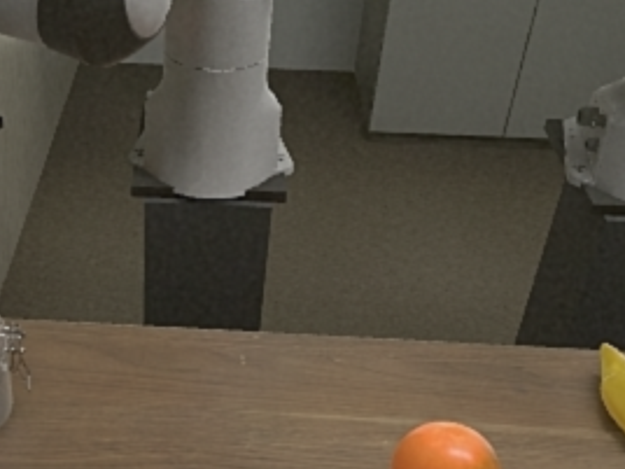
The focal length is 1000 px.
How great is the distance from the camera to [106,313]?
91.18 inches

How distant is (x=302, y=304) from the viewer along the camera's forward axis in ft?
7.971

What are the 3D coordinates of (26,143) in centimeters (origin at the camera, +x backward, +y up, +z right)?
(-259.3, 24.2, -74.9)

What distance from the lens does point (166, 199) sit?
110.5 centimetres

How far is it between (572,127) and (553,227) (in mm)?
122

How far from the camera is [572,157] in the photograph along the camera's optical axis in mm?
1234

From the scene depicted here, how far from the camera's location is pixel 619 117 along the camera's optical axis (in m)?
1.153

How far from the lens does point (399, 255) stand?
265.3cm

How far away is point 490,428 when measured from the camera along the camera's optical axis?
84.7 cm

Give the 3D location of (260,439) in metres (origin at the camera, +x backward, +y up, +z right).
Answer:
(-0.802, -0.166, -0.042)

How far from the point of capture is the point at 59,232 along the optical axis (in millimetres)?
2586

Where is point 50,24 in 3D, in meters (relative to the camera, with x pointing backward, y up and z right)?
(-0.612, 0.128, -0.160)

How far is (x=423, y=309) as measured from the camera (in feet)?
8.089
